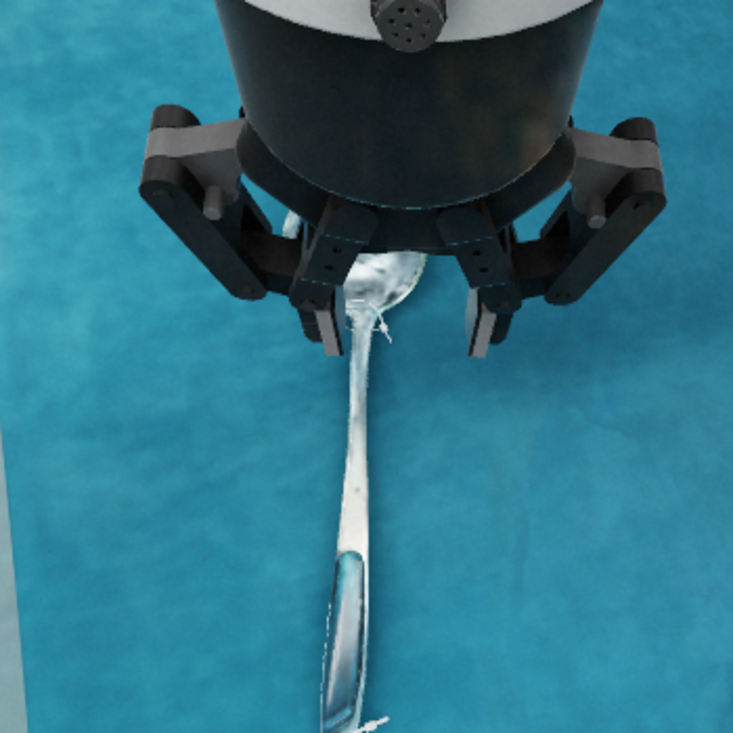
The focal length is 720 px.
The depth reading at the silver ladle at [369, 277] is 385mm.
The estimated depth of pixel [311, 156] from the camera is 144mm.
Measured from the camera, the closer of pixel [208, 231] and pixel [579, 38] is pixel [579, 38].
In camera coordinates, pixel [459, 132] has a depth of 130mm.
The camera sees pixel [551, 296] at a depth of 226mm.
